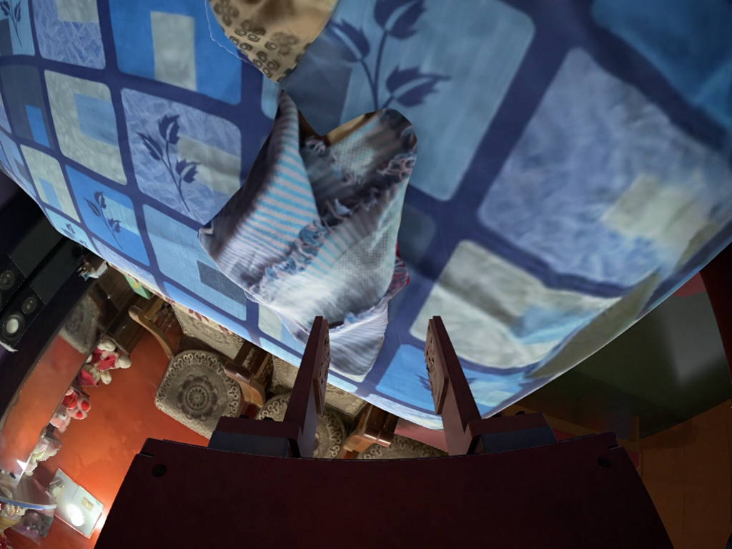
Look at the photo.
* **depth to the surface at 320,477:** 7.6 centimetres
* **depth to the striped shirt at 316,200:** 31.3 centimetres
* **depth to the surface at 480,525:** 6.2 centimetres
